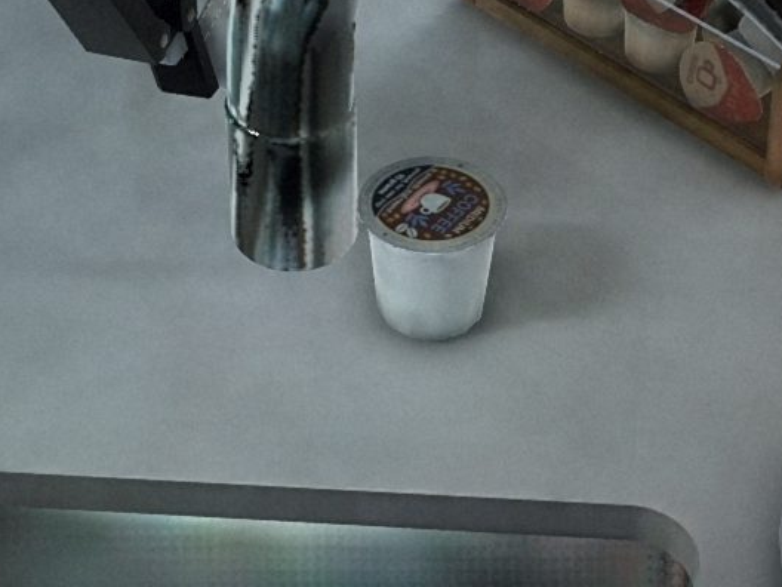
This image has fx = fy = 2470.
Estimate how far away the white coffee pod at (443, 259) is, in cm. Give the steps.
Physical span ~ 6.1 cm
Endpoints: (422, 157), (459, 333)
Span in pixels = sqrt((459 - 422)**2 + (333 - 157)**2) = 180 px
Depth = focal length * physical span / span in pixels = 2470 * 6.1 / 180 = 83.7 cm
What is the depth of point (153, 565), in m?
0.817
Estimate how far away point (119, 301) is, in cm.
85.7
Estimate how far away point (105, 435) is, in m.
0.806
